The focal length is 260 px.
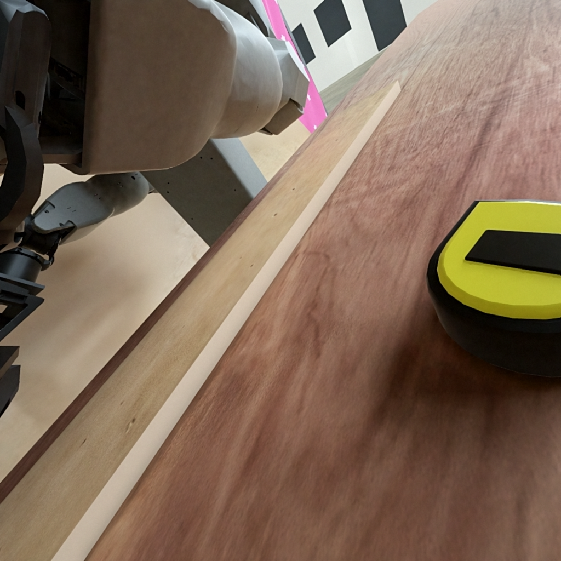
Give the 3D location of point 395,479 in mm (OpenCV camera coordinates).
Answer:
(44, 76, 100)

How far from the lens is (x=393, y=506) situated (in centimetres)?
9.5

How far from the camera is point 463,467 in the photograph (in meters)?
0.092

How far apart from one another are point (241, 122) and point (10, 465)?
1161 millimetres

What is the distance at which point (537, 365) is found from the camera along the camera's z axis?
89 mm

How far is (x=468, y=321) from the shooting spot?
9.4cm

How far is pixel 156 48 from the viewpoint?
4.52 inches

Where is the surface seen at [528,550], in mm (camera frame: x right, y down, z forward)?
(70, 76, 73)

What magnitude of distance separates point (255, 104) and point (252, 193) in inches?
13.68

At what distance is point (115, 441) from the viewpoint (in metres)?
0.186

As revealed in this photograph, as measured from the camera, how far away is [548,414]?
0.089m

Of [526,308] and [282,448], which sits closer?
[526,308]

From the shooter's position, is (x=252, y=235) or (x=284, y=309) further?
(x=252, y=235)

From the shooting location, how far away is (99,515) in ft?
0.520

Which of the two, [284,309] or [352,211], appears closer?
[284,309]

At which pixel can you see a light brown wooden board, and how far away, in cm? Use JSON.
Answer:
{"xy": [44, 524], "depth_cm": 16.7}

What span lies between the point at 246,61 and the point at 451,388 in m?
0.259

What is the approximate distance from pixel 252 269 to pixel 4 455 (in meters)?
1.081
